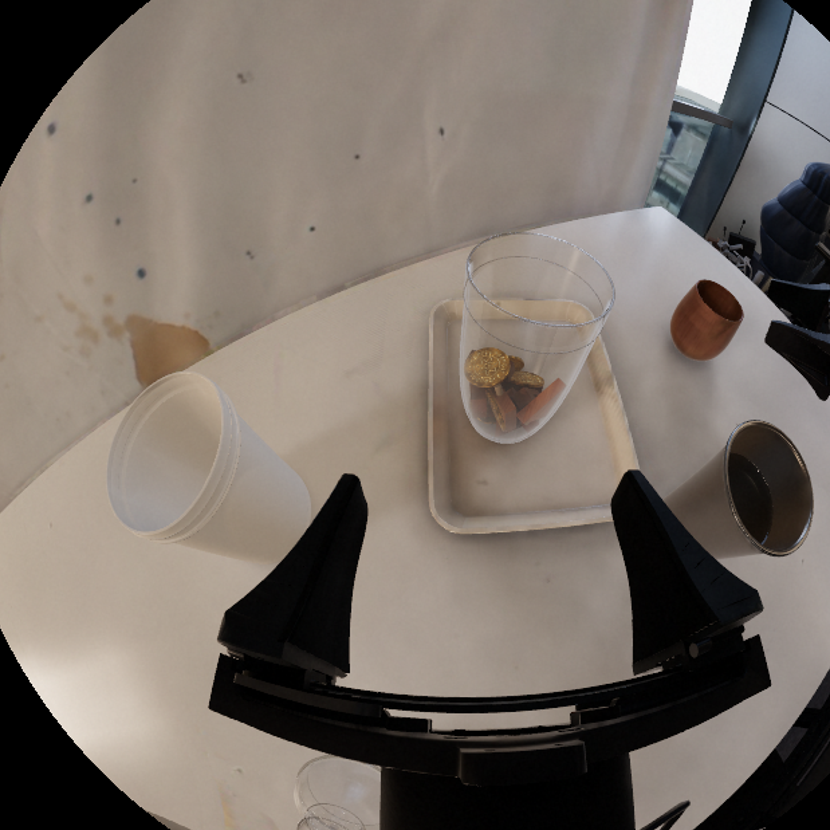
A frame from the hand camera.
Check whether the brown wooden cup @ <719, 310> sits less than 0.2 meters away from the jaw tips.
No.
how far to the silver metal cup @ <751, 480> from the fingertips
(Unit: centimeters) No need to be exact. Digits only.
21
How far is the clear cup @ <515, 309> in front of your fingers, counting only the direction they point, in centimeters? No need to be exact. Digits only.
17
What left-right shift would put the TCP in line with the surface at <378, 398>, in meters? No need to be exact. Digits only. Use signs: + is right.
-0.09
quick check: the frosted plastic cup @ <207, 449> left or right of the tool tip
left
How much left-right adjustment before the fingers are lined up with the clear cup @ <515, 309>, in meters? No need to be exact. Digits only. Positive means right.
+0.03
